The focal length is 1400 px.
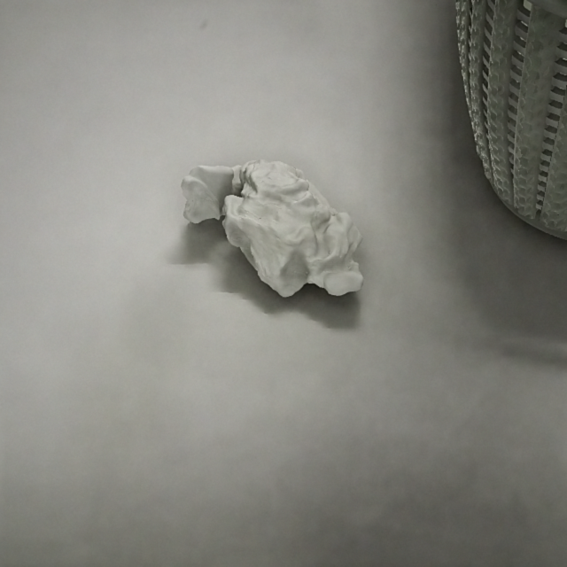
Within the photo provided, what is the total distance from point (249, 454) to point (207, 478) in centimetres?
1.2

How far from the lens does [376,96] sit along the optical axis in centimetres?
42.7

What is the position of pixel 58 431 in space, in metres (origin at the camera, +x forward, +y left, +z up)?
(0.354, 0.057, -0.037)

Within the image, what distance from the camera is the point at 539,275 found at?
0.384 metres

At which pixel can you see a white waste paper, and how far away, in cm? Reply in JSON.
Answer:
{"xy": [322, 253], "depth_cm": 36.8}

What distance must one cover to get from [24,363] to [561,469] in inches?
5.53

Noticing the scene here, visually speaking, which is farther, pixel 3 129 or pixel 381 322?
pixel 3 129

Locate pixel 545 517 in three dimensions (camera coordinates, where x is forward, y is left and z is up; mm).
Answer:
(338, -63, -57)

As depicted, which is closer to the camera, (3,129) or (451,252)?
(451,252)

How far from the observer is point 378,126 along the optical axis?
419mm

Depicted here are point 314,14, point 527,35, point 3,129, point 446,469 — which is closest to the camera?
point 527,35

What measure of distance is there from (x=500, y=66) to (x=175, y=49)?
13.5 cm

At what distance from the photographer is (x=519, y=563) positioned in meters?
0.331

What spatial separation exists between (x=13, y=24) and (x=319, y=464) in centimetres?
18.9

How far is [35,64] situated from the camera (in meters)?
0.437

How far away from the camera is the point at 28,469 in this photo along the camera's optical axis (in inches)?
13.67

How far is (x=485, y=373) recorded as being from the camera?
364mm

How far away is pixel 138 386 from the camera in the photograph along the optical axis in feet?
1.188
